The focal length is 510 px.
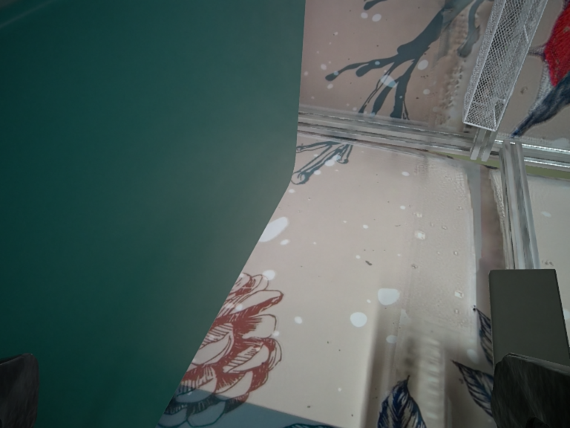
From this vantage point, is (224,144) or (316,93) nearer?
(224,144)

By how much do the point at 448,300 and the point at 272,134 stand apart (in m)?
0.49

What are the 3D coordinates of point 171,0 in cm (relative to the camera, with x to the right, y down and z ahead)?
(-3.9, -7.4, 17.7)

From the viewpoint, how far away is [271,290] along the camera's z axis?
716 mm

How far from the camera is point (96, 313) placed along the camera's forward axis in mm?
181

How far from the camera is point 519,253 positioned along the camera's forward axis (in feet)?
2.28

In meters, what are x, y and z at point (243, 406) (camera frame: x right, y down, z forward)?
(-0.049, 0.227, 0.597)

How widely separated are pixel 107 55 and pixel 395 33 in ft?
2.54

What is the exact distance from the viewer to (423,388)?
627 millimetres

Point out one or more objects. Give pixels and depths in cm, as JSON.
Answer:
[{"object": "white wire mesh basket", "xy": [466, 99], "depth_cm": 81.0}]

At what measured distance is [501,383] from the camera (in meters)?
0.10

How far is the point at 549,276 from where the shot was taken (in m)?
0.53

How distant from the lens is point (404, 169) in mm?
919

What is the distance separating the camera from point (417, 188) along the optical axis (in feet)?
2.90

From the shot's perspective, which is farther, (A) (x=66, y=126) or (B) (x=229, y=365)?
(B) (x=229, y=365)

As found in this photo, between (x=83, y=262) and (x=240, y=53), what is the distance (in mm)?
134

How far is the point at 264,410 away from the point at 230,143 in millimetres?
426

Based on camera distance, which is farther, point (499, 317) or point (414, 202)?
point (414, 202)
